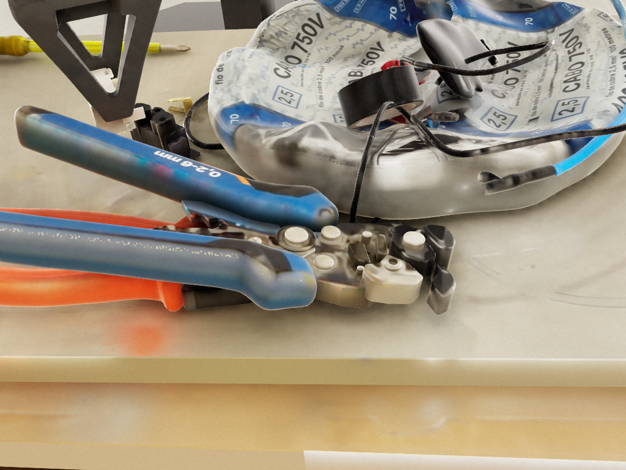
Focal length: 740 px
The photo places the blue-handled wire stripper seen at column 362, row 268 at a depth of 29.5 centimetres.
A straight line from the blue cable seen at column 585, row 152 to the black cable seen at column 185, row 125 would be 22.4 centimetres long.
Measured point to point, the point at column 97, row 186 and the blue-handled wire stripper seen at column 362, row 268 are 17.6 centimetres apart.
The camera sees the point at column 525, row 115 at a depth of 39.1 centimetres.
